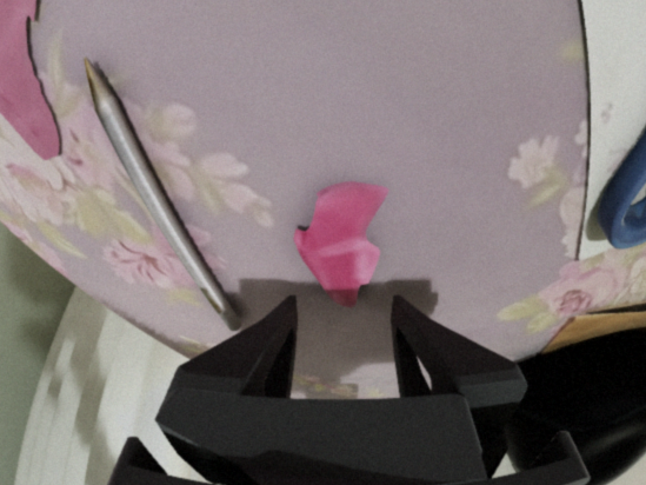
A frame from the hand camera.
Estimate the camera's range to the crumpled pink scrap @ (x=339, y=247). (Unit: millimeters)
approx. 134 mm
Estimate the camera's range to the ballpoint pen @ (x=182, y=251). (Unit: millimeters)
approx. 135 mm
Estimate the camera's range to point (x=463, y=194). (Unit: millimeters)
approx. 119 mm
